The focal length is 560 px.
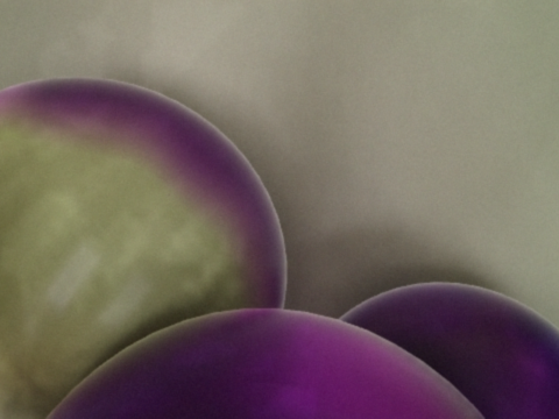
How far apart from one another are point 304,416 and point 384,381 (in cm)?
1.2

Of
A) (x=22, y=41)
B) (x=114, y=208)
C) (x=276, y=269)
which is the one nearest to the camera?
(x=114, y=208)

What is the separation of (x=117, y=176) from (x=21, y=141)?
17 mm

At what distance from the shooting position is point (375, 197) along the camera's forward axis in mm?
153

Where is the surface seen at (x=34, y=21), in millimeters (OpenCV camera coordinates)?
(-63, -48, 141)

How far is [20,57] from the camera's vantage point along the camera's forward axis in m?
0.142

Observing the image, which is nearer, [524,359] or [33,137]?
[33,137]

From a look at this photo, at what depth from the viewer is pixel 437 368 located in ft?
0.358

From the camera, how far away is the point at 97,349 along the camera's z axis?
8.9 cm

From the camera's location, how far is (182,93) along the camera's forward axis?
0.146 metres

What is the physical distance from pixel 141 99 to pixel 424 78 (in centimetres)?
8.3

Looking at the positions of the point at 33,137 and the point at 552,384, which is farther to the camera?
the point at 552,384

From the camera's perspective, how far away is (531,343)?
0.375 ft

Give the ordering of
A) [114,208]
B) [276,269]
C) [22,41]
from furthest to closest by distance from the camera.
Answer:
1. [22,41]
2. [276,269]
3. [114,208]

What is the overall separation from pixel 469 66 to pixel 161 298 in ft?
0.351

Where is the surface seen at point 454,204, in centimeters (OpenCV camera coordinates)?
(4.9, -0.1, 15.5)

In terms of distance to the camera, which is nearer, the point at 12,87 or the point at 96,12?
the point at 12,87

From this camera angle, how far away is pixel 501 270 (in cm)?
15.8

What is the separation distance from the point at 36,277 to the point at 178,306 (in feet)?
0.074

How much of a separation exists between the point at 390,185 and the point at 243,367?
0.317 feet

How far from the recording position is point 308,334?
0.073m

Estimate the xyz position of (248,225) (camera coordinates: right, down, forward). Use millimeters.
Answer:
(-6, 3, 101)

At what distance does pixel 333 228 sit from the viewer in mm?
153
